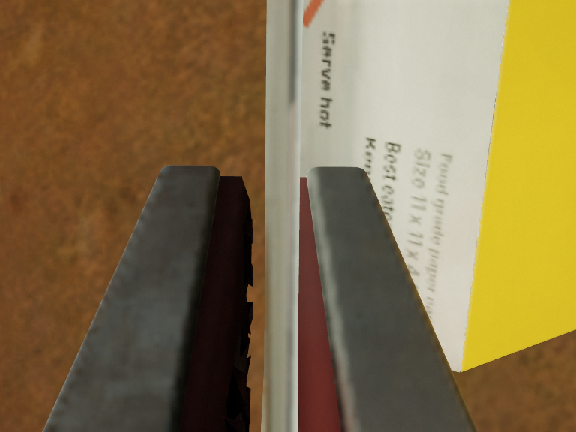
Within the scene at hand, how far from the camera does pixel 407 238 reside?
137 millimetres

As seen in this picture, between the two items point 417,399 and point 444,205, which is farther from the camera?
point 444,205

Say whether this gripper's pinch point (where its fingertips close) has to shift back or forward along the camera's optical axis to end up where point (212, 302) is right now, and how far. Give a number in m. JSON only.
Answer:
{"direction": "back", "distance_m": 0.024}

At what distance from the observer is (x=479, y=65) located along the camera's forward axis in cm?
11.8

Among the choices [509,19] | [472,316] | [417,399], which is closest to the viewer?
[417,399]

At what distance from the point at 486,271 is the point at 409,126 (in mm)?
29

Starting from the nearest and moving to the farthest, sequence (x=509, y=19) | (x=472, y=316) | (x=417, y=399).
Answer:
1. (x=417, y=399)
2. (x=509, y=19)
3. (x=472, y=316)

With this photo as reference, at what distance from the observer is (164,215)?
57 millimetres

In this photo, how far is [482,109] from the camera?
0.120 m

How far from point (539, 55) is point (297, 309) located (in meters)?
0.112

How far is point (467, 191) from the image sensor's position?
126mm

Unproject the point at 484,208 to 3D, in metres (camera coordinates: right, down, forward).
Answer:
(0.032, -0.001, 0.126)

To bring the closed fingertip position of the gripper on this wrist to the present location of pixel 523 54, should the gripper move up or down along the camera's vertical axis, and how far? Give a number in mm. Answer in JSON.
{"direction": "up", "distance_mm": 29}

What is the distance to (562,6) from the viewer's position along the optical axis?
4.64 inches

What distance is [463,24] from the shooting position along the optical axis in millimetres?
118

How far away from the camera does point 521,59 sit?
0.118m

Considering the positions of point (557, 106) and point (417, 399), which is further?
point (557, 106)

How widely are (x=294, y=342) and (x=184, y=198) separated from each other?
42mm

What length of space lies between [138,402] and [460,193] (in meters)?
0.098

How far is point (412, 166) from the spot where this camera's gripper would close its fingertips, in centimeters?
6.6

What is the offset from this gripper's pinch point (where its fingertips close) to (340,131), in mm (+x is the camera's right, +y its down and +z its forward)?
(12, -19, 68)

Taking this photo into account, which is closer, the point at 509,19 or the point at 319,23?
the point at 509,19

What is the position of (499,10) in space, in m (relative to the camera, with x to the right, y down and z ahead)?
(0.031, -0.031, 0.113)

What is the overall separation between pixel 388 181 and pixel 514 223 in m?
0.023

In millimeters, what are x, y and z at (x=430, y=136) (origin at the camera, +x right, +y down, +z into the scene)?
(24, -13, 127)

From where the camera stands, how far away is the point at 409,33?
0.124m
